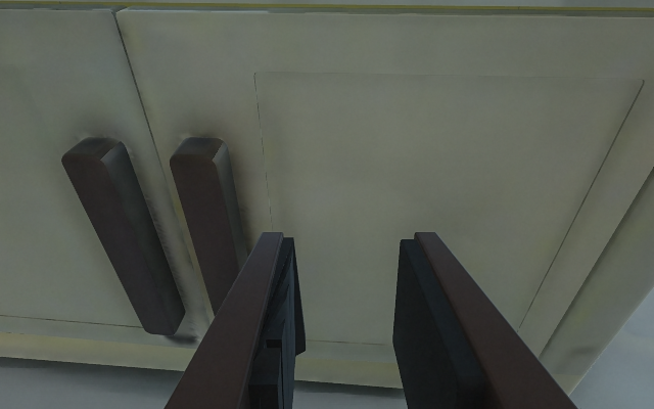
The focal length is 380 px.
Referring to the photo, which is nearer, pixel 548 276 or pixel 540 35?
pixel 540 35

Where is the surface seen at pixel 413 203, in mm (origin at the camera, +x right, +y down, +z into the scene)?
(25, 0, 109)

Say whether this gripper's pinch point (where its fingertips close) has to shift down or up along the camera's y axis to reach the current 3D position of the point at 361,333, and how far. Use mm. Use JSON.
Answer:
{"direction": "down", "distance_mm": 32}

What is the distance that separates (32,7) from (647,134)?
0.14 metres

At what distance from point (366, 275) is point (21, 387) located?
18.0cm

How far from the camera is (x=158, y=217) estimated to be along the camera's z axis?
11.8cm

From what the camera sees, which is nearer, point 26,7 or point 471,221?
point 26,7

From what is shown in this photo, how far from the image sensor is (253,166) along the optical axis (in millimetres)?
104

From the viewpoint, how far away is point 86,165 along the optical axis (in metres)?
0.10

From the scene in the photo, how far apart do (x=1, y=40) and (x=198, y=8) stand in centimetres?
4.8

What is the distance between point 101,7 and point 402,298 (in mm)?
90

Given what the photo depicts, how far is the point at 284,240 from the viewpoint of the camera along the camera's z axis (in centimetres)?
7.2

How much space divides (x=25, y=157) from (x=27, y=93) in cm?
2.2

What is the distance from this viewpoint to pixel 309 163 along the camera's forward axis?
0.10 m

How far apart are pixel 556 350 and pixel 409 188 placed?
9.6cm

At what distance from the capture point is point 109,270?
0.14 meters

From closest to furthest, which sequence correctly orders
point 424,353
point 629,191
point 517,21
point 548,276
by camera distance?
point 424,353, point 517,21, point 629,191, point 548,276

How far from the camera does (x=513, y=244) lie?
0.379ft

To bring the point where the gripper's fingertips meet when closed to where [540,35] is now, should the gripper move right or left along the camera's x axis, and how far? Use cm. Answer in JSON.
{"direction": "right", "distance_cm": 4.0}

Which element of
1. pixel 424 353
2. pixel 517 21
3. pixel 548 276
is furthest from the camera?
pixel 548 276

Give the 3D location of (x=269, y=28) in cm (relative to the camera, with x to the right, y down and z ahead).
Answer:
(-1.2, -3.8, 8.2)

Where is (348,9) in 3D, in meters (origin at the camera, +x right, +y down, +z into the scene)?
(0.005, -0.042, 0.083)

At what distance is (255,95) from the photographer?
0.09 m

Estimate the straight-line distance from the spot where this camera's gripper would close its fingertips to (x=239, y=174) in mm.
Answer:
47

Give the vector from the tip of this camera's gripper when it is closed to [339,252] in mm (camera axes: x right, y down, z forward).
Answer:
(0, -3, 43)

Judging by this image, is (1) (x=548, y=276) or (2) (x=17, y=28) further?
(1) (x=548, y=276)

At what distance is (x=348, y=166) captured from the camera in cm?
10.2
